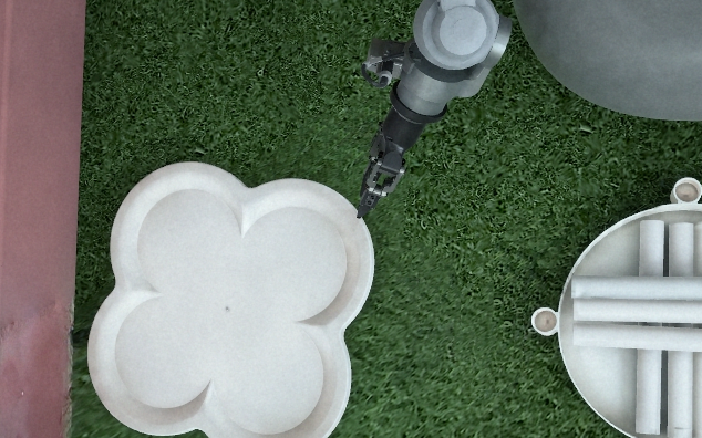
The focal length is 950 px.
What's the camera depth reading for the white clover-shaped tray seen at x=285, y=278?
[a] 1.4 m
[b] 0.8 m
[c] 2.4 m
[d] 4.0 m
[a] 1.4 m

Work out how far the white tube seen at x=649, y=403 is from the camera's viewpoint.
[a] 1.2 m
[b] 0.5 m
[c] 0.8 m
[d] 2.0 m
[a] 1.2 m

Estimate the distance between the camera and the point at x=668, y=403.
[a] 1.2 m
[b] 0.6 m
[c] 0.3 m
[a] 1.2 m

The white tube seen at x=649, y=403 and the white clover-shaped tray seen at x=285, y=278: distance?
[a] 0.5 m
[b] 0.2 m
[a] 0.5 m

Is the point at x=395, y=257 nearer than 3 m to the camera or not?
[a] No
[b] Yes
[b] Yes

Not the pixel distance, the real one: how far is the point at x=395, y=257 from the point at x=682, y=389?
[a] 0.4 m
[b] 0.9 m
[a] 0.4 m

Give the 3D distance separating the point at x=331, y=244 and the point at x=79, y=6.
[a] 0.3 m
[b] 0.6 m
[b] 0.6 m

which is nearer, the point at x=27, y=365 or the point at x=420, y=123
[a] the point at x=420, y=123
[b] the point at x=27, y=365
[a] the point at x=420, y=123

